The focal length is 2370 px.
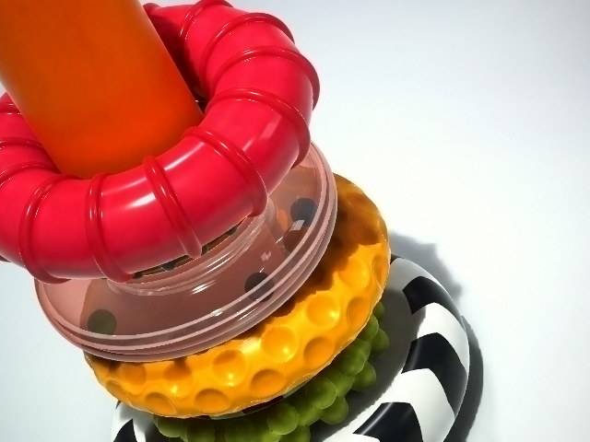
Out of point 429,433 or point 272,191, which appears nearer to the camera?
point 272,191

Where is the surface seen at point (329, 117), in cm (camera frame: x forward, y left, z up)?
(76.9, -1.1, 3.4)

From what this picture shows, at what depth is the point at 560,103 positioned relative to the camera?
72.4 centimetres

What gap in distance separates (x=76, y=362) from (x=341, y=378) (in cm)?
13.5

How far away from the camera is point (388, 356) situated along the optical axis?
2.078ft

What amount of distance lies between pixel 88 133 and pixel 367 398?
0.362 feet

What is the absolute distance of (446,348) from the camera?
63.2 centimetres

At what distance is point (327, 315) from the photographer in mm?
600

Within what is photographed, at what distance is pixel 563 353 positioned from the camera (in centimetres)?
64.4

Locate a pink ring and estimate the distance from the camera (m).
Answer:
(208, 183), 0.562 m

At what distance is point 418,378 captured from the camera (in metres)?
0.62

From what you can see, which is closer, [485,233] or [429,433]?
[429,433]

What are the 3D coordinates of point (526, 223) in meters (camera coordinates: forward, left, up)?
(0.690, -0.068, -0.001)

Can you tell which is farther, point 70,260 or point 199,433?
point 199,433

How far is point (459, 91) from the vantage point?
29.51 inches

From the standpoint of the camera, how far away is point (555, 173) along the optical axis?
2.299 feet

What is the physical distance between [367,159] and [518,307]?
0.10 m

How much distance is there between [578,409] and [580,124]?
11.7 centimetres
